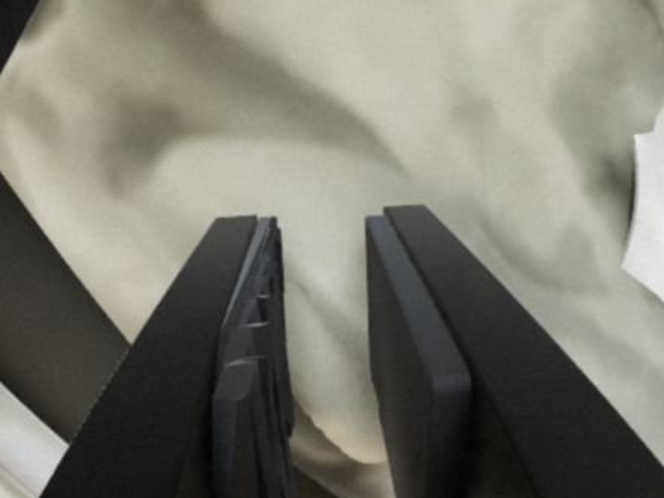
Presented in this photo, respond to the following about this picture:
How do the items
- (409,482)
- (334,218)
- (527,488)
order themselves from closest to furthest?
(527,488) → (409,482) → (334,218)

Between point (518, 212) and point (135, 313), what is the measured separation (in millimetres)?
71

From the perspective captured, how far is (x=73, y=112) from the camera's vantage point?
0.096 meters

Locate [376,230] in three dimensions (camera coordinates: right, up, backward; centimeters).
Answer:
(0.6, 0.3, -7.2)

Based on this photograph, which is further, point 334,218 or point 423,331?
point 334,218

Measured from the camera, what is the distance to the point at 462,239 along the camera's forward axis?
0.089m

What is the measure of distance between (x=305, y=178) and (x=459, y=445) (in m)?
0.057

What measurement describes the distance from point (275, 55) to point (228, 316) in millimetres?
58

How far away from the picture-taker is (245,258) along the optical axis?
63mm

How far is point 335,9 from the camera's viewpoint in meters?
0.088

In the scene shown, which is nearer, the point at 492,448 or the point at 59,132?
the point at 492,448

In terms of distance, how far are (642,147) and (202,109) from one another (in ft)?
0.282

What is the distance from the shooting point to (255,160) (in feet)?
0.284

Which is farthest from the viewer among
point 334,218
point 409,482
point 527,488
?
point 334,218

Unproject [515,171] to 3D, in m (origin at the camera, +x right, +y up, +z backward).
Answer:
(0.033, 0.014, -0.091)

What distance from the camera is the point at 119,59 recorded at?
0.093m

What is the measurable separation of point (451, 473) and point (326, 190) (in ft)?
0.182

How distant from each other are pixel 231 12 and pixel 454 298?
0.224 feet

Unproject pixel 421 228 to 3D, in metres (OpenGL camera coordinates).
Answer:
(0.012, 0.003, -0.068)

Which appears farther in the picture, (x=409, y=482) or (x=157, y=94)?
(x=157, y=94)

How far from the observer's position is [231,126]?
0.286ft

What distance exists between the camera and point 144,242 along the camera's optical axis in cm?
9.1

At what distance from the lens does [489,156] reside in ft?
0.301
